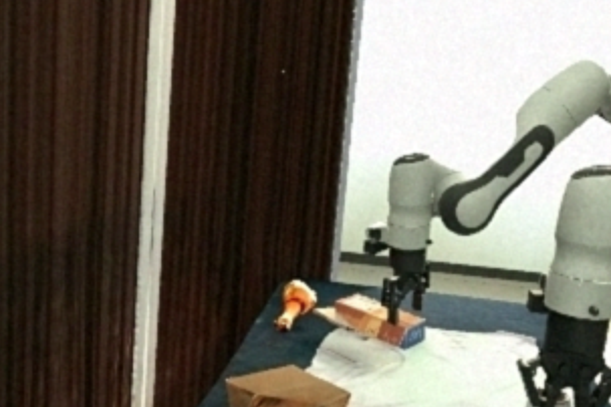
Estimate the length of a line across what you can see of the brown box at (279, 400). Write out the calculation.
True size ~ 17.7 cm
Edges: (230, 403), (350, 398)
Size in pixels = sqrt((350 - 230)**2 + (403 - 398)**2) = 120 px
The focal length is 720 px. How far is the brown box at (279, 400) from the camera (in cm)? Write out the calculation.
Distance from the camera = focal length * true size / size in pixels = 720 * 17.7 / 120 = 106.2 cm
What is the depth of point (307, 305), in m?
1.601
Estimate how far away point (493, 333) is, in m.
1.638
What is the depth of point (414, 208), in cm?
136.9
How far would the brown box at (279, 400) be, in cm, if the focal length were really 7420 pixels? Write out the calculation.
Distance from the camera = focal length * true size / size in pixels = 7420 * 17.7 / 120 = 1094.5 cm
